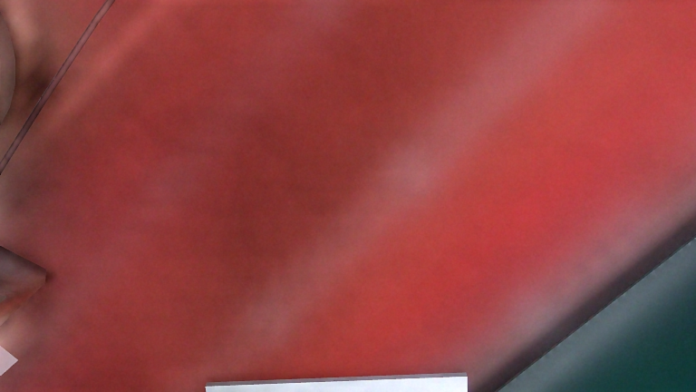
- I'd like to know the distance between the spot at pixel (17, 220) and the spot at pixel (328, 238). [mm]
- 51 mm
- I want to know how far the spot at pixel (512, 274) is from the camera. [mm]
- 107 mm
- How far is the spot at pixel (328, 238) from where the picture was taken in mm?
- 106 mm
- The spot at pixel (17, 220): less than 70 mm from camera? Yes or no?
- No
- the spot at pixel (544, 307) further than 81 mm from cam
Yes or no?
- Yes
